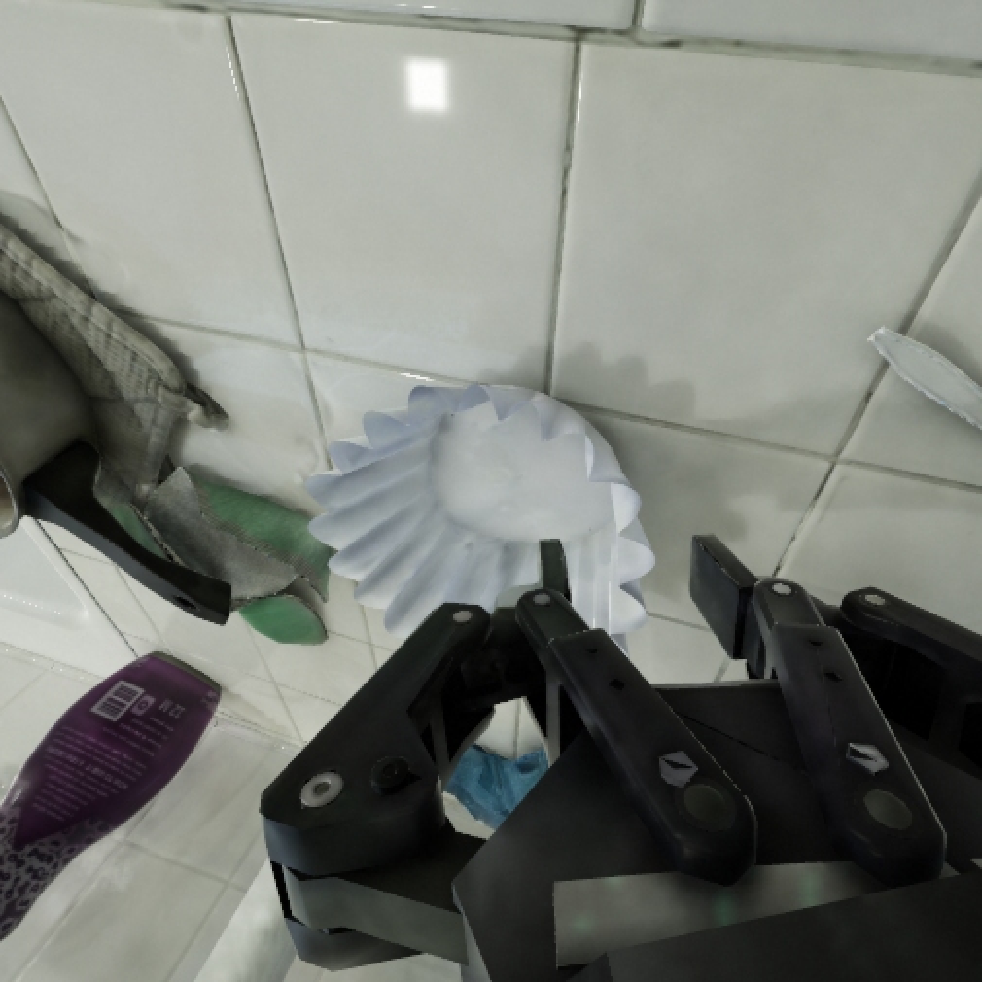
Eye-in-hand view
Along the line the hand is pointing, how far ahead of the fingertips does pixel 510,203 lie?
roughly 3.5 cm

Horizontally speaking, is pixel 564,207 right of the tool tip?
no

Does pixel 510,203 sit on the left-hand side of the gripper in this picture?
yes

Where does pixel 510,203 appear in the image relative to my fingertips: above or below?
above

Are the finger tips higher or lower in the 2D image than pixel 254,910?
higher

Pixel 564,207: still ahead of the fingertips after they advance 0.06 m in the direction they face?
no

